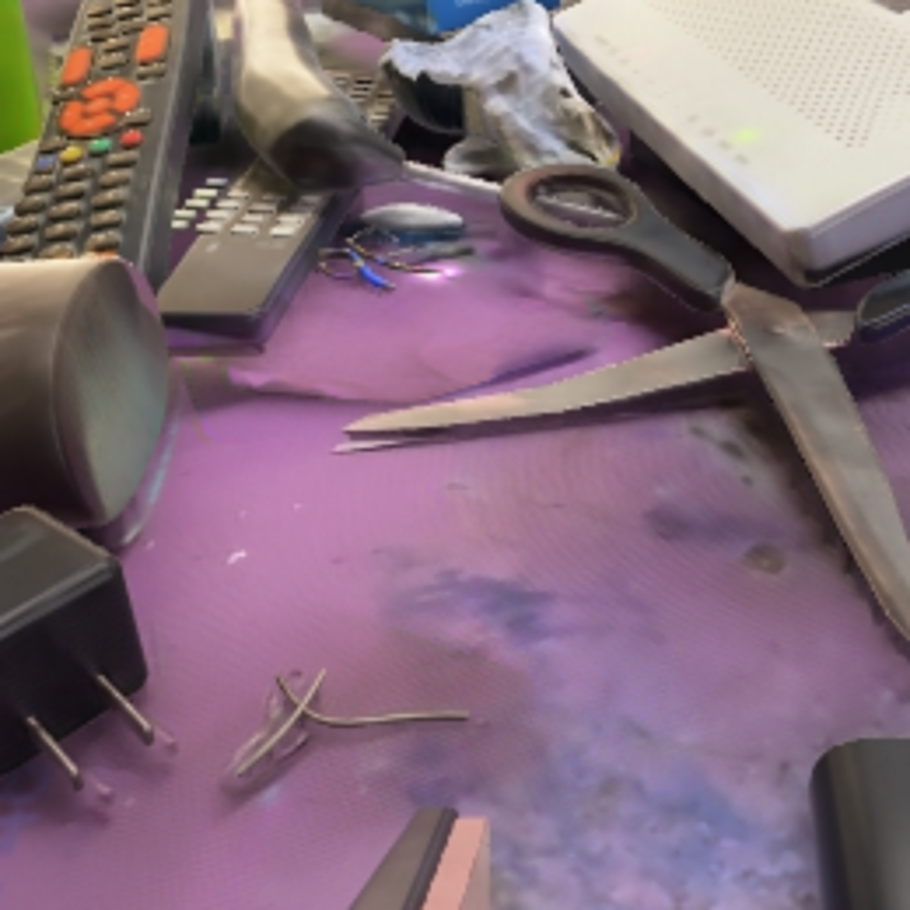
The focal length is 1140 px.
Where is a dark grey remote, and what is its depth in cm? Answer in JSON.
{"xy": [78, 204], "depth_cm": 32.3}
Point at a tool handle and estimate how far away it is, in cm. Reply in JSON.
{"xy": [313, 106], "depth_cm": 34.1}
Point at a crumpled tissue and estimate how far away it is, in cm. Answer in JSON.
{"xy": [502, 50], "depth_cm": 38.0}
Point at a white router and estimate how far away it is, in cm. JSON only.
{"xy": [859, 145], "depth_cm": 29.6}
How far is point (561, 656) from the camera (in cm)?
21.9
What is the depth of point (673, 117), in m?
0.33
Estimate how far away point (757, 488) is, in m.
0.26
